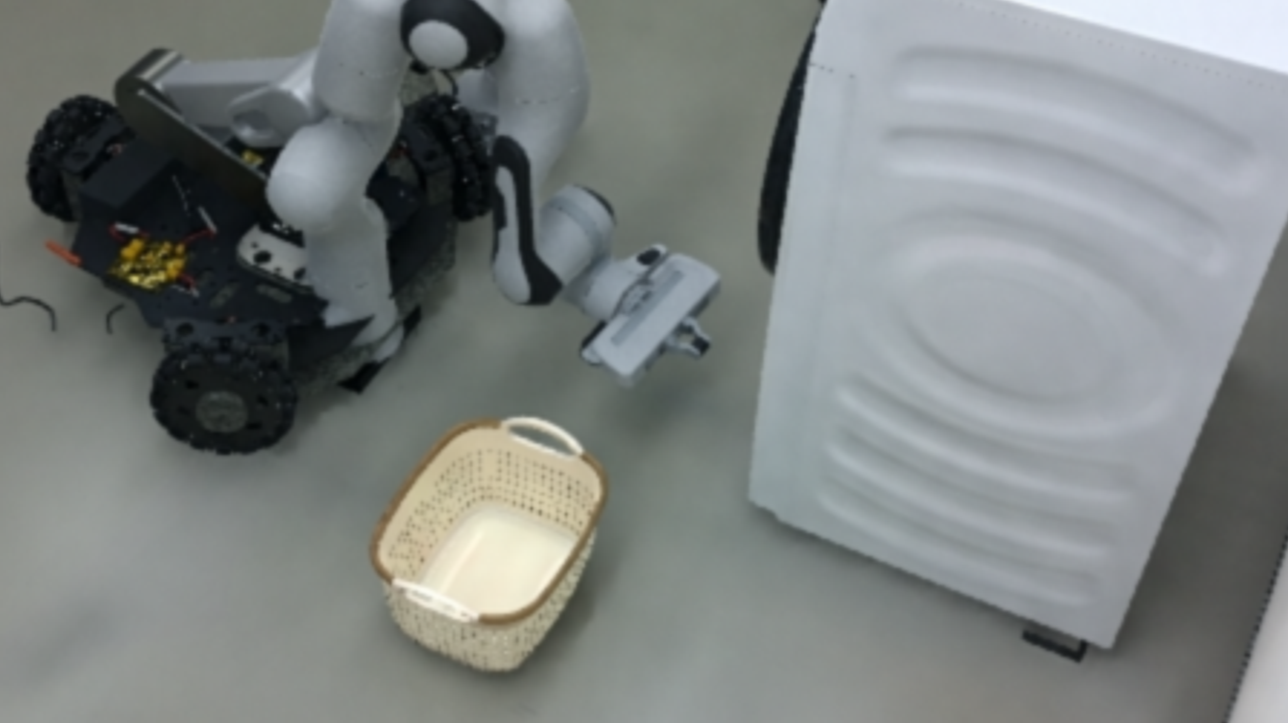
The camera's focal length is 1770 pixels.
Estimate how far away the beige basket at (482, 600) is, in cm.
222.3
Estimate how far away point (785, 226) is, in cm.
195.4
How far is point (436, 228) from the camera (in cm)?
256.3
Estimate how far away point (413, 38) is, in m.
1.985
